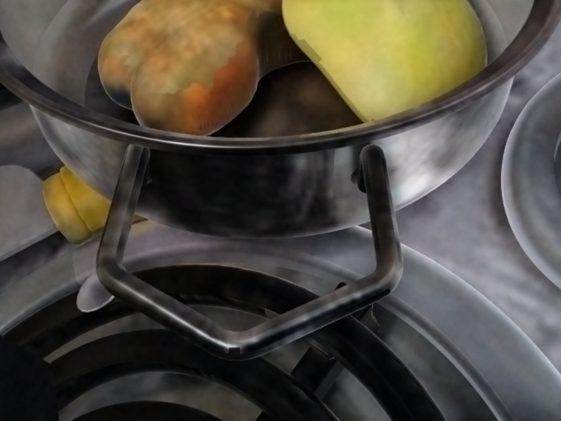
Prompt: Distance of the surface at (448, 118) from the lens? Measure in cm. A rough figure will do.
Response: 9 centimeters, roughly.

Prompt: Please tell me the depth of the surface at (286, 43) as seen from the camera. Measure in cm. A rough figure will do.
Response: That's 12 centimeters.

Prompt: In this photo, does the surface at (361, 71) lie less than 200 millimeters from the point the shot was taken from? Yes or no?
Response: yes

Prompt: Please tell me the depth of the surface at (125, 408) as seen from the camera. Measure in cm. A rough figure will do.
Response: It's 10 centimeters away.

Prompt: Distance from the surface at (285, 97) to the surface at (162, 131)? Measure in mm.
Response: Around 46 millimeters, point to point.

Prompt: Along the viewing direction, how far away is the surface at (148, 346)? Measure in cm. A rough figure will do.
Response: Approximately 10 centimeters.

